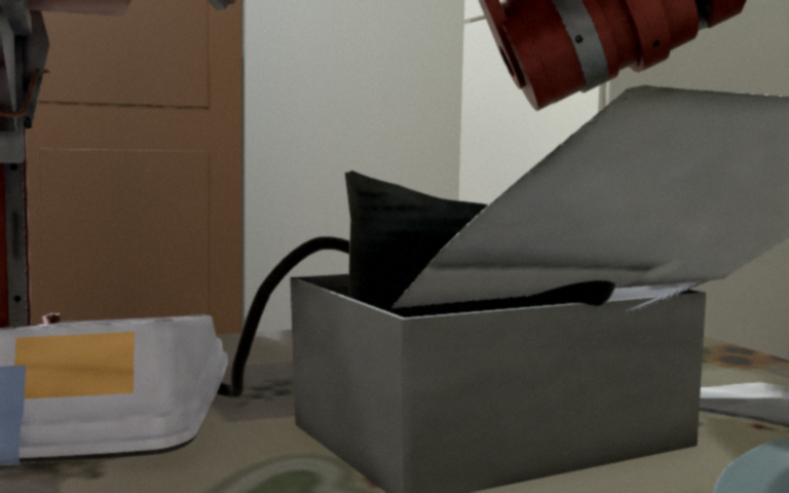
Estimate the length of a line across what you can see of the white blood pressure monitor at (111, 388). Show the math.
Actual span ≈ 5.8 cm
Opposite edges: (108, 320), (116, 457)
Span in pixels = √((116 − 108)² + (457 − 320)²) = 137 px
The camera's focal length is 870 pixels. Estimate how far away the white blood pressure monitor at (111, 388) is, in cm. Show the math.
Distance = focal length × actual span ÷ span in pixels = 870 × 5.8 ÷ 137 = 36.8 cm
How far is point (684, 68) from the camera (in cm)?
193.5
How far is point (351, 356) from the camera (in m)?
0.35
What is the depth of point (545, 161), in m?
0.24
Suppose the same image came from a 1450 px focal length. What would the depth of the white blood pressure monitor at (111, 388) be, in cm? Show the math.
Distance = focal length × actual span ÷ span in pixels = 1450 × 5.8 ÷ 137 = 61.4 cm
